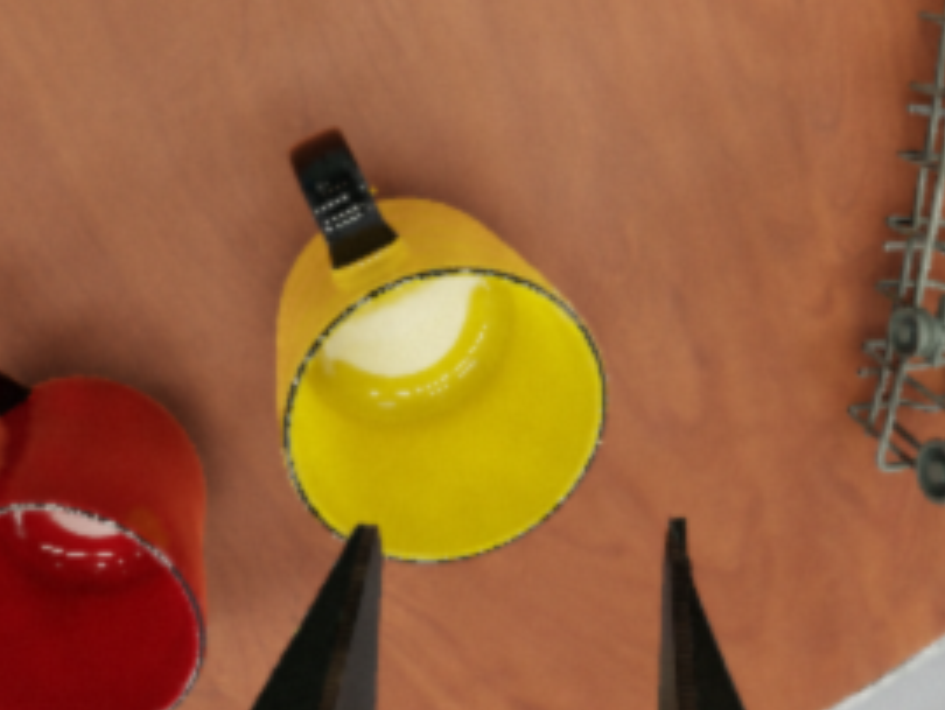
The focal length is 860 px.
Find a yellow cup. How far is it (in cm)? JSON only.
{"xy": [442, 445], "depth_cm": 28.5}
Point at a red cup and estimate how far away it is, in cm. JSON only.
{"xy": [57, 501], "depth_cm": 18.8}
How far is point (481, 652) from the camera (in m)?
0.385
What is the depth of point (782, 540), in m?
0.420
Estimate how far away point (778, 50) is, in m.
0.286
